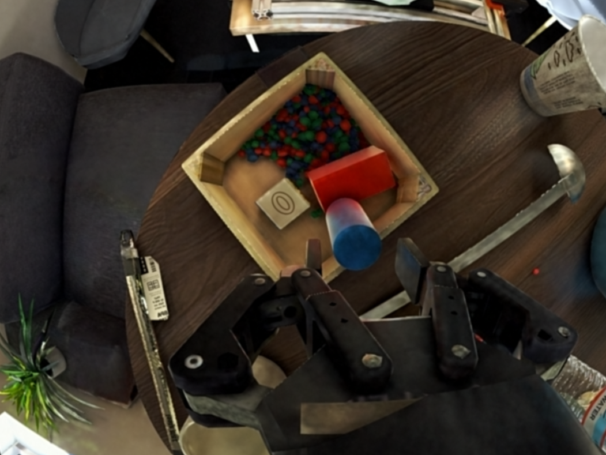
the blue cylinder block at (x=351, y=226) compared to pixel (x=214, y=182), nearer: the blue cylinder block at (x=351, y=226)
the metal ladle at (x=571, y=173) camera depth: 7.9 inches
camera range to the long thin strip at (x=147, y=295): 10.4 inches
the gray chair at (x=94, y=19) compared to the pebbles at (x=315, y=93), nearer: the pebbles
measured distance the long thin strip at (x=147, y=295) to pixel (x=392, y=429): 11.2 inches
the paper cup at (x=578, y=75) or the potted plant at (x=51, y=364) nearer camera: the paper cup
